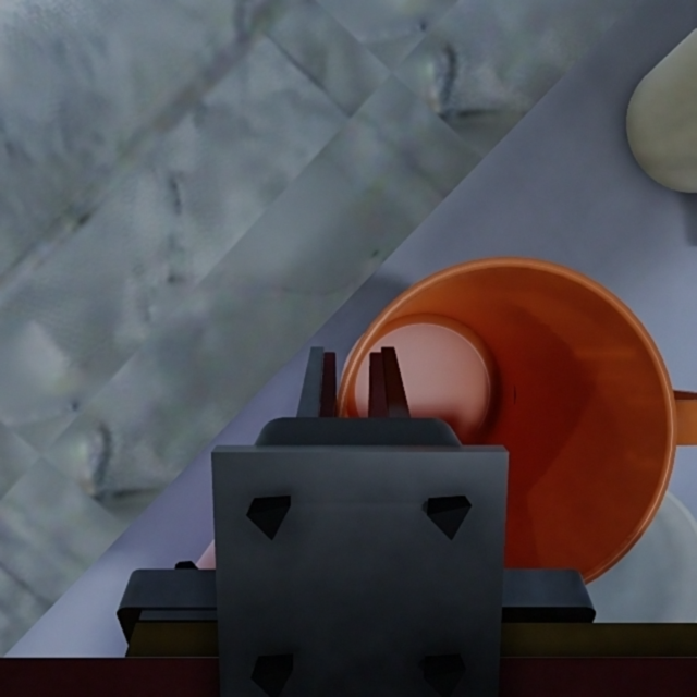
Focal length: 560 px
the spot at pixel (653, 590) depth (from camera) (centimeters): 23.5
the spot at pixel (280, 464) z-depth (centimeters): 5.1
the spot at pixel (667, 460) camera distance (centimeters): 13.3
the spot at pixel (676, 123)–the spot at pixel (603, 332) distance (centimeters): 15.5
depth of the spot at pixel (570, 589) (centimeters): 7.9
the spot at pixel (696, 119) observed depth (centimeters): 23.1
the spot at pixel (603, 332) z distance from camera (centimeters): 14.5
